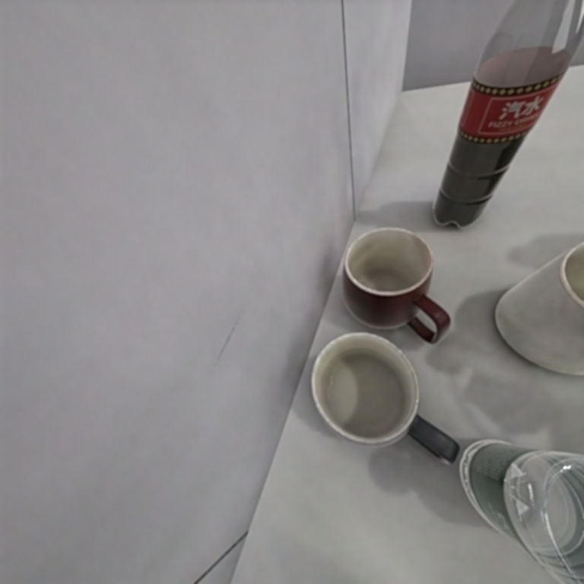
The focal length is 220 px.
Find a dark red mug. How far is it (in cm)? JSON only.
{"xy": [379, 268], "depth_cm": 27.0}
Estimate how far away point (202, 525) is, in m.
0.144
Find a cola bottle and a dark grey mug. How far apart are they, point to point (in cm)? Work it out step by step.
Cola bottle: pixel (546, 52), depth ≈ 15.6 cm
Dark grey mug: pixel (369, 377), depth ≈ 21.5 cm
Gap in the image plane ≈ 26.9 cm
Depth gap = 21.5 - 15.6 = 5.9 cm
Straight-line distance = √(gap in the image plane² + depth gap²) = √(26.9² + 5.9²) = 27.5 cm
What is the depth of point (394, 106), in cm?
47.0
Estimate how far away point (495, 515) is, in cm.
14.2
